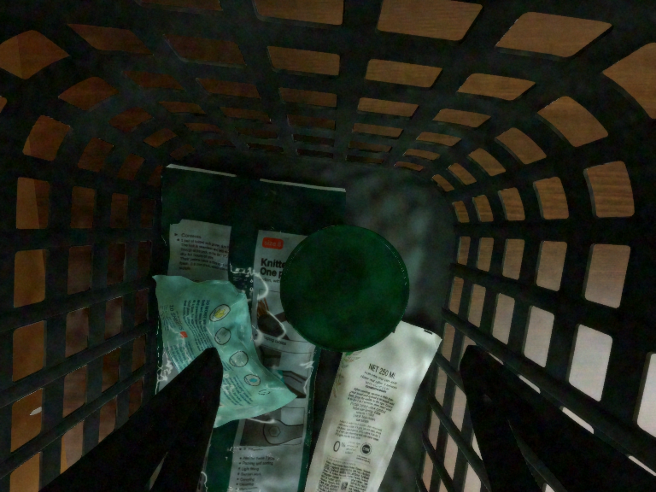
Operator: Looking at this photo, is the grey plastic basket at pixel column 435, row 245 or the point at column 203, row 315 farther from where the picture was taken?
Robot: The more distant is the grey plastic basket at pixel column 435, row 245.
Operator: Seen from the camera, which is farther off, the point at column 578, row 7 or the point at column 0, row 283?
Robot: The point at column 0, row 283 is the more distant one.
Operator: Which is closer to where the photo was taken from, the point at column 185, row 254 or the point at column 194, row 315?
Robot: The point at column 194, row 315 is closest.
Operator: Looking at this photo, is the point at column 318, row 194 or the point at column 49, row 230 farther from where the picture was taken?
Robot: I think the point at column 318, row 194.
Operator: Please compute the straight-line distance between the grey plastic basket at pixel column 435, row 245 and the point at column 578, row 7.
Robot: Around 166 mm.
